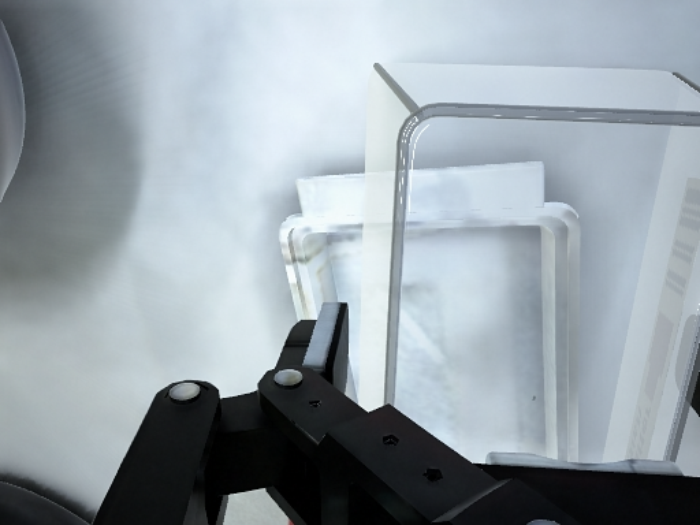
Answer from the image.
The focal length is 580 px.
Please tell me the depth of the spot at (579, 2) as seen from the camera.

6.4 in

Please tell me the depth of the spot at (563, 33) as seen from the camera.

6.6 in

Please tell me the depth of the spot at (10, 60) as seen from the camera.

8.1 in

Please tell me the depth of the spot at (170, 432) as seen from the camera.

3.8 in

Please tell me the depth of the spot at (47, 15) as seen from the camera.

8.3 in

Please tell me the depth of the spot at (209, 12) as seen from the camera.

7.6 in

